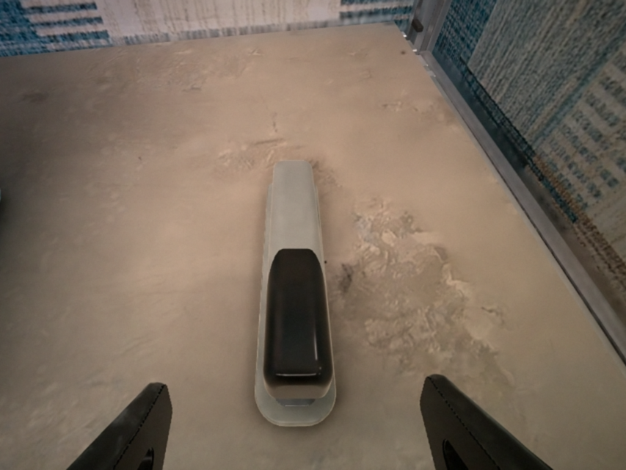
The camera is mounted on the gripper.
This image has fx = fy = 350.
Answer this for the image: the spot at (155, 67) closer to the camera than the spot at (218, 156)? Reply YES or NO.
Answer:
NO.
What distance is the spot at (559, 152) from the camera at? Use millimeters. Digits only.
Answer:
293
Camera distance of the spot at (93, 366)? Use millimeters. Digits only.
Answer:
181
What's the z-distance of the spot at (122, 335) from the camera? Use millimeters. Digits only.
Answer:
190
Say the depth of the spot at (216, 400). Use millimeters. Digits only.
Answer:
177
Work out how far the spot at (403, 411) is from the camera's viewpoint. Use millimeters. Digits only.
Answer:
182
